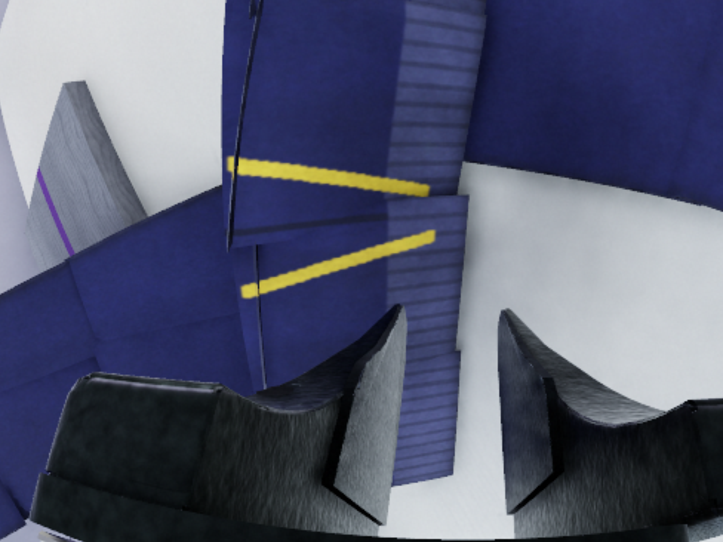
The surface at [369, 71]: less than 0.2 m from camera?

Yes

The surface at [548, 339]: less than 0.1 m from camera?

No

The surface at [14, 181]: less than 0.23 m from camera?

No

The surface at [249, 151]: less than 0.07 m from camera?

No

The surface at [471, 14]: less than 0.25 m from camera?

Yes

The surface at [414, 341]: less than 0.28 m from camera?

Yes

